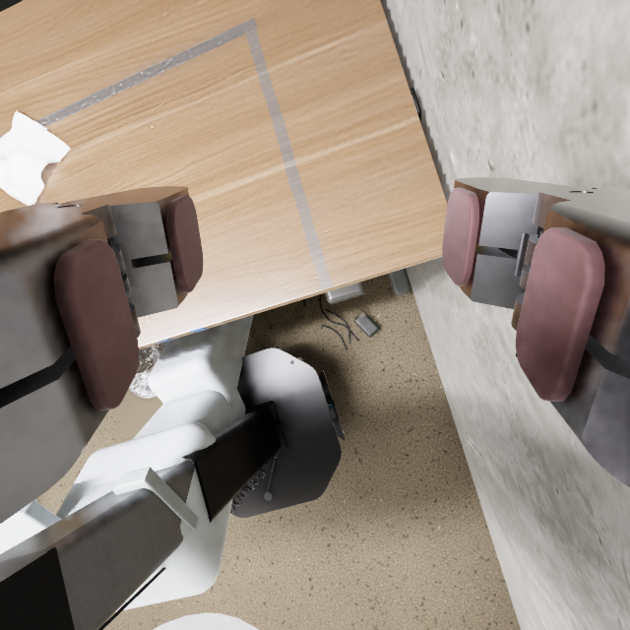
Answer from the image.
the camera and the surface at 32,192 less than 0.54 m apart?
no
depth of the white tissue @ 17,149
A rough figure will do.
about 0.71 m
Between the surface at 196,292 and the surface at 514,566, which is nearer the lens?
the surface at 196,292
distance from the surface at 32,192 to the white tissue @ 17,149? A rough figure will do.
about 0.09 m
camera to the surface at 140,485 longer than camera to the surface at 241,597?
no
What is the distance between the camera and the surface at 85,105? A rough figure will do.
about 0.70 m
